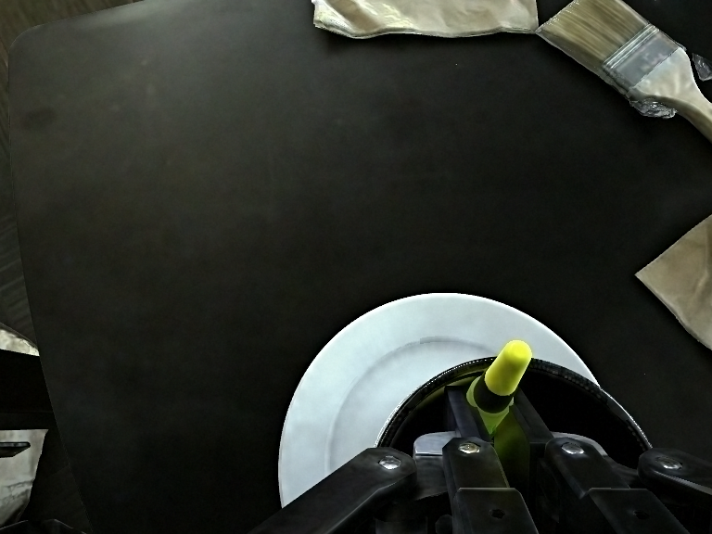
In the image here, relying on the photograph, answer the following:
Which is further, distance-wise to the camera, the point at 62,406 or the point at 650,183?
the point at 650,183

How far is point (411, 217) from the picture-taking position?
1.130ft

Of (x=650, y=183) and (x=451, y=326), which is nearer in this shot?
(x=451, y=326)

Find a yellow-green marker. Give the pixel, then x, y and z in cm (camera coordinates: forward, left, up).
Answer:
[501,384], at (12.9, -3.6, -2.9)

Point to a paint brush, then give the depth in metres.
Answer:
(654, 60), 0.353 metres

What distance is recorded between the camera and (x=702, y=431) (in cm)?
30.1

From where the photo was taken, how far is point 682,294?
32.0cm

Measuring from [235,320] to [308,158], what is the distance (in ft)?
0.387

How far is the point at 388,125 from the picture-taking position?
0.363 meters

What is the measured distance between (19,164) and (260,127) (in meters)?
0.166

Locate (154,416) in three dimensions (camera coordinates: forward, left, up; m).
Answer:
(0.316, 0.119, -0.088)

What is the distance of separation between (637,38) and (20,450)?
565 mm

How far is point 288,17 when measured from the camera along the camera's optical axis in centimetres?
39.1

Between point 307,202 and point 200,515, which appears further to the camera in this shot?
point 307,202

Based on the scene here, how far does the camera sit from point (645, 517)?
0.089 metres

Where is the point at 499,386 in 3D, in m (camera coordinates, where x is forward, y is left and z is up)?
(0.130, -0.035, -0.029)

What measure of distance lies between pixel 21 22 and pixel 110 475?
134.5 centimetres

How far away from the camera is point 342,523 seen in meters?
0.096

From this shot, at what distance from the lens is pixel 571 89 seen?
0.366m
